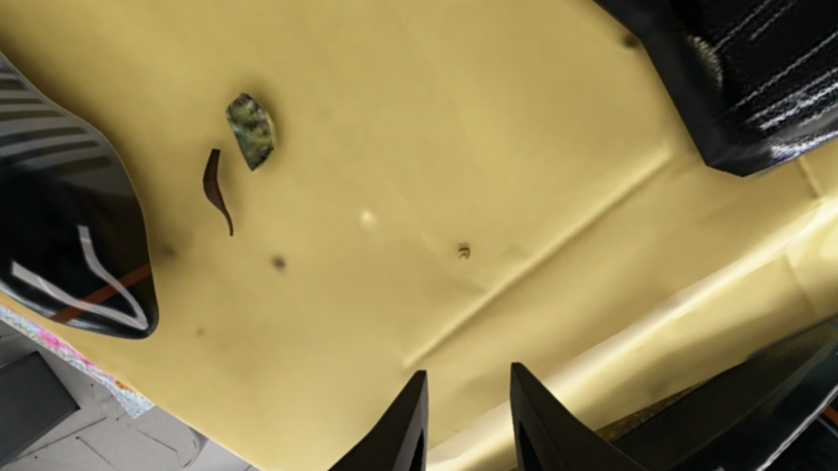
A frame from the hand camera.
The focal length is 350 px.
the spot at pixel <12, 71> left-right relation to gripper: Left.
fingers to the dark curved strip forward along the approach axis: 35 millimetres.
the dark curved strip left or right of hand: Left.
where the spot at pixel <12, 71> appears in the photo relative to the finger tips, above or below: Above.
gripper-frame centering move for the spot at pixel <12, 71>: 139 millimetres left, 89 millimetres up.
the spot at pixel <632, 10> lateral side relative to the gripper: Right.
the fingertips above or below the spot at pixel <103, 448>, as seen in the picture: Above.
